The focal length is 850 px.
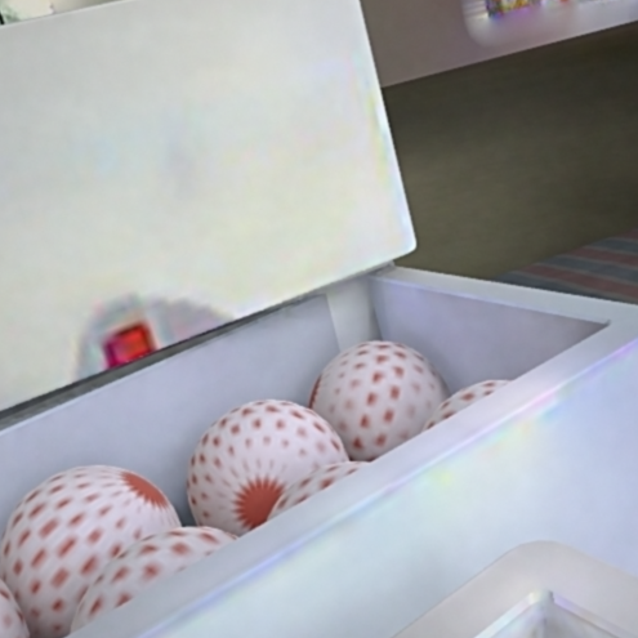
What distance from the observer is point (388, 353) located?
426mm

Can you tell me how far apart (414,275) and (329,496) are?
212mm

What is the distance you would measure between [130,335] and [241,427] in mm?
73

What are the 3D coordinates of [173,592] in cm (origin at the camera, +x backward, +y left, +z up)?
(-23.5, 3.9, -7.4)

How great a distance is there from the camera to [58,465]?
40.8cm

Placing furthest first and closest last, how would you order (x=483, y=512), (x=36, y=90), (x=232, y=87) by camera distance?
(x=232, y=87) → (x=36, y=90) → (x=483, y=512)

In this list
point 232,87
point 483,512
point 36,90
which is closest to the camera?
point 483,512

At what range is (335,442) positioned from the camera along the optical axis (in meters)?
0.396

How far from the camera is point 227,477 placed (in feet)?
1.230

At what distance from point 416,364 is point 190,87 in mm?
173

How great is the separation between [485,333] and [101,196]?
18.9 centimetres

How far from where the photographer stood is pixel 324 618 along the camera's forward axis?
0.250 metres

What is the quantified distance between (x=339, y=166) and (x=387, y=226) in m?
0.043

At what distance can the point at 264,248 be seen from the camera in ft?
1.413

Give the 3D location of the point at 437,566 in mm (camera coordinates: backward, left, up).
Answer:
(-270, -38, -79)

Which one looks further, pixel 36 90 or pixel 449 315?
pixel 449 315

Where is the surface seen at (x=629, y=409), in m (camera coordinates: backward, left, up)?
(-0.308, -0.116, -0.034)

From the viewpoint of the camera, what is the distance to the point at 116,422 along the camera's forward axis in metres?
0.419

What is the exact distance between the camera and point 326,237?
443 millimetres

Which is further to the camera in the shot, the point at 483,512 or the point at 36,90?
the point at 36,90

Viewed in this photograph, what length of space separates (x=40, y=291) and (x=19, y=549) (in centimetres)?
11.3

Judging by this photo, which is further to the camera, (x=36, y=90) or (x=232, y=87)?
(x=232, y=87)

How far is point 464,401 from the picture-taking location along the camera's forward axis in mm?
348
